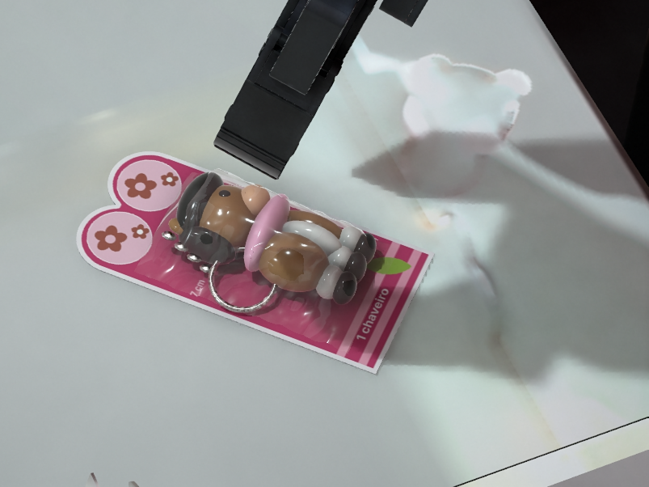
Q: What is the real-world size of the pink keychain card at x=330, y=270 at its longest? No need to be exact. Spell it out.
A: Twelve centimetres.
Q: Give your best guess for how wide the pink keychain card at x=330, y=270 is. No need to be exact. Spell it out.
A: Five centimetres.
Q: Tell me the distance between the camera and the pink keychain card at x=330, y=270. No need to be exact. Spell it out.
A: One hundred nineteen centimetres.
